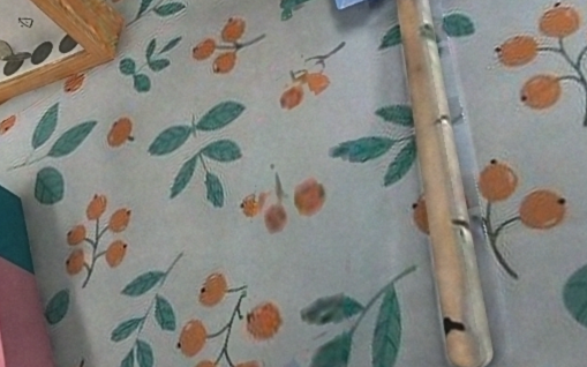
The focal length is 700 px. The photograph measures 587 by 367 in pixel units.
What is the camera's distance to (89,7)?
1.839 feet

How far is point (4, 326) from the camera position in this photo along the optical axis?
42.0 centimetres

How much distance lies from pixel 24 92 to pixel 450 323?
0.459 m

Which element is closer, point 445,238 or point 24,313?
point 445,238

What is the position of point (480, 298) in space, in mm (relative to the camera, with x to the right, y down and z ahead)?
(83, 50, 317)

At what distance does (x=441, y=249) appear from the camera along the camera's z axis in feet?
1.084

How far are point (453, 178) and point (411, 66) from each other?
0.256ft

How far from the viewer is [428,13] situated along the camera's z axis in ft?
1.354

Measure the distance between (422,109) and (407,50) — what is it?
0.046m

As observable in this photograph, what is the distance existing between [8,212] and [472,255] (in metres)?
0.344

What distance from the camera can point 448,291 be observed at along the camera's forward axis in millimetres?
319

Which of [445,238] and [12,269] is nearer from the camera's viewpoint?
[445,238]

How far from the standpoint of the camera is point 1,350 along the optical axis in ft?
1.326

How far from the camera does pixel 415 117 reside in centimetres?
37.6

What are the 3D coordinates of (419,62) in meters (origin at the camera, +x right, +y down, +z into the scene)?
(0.070, -0.067, 0.390)

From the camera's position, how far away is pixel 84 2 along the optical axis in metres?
0.556
